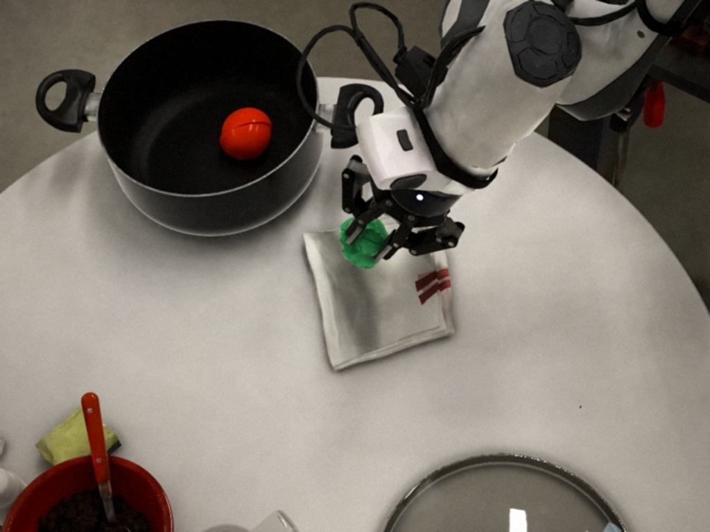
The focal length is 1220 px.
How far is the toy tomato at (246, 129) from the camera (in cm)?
138.4
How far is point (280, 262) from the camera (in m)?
1.33
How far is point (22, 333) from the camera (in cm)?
131.2
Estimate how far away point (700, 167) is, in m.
2.24
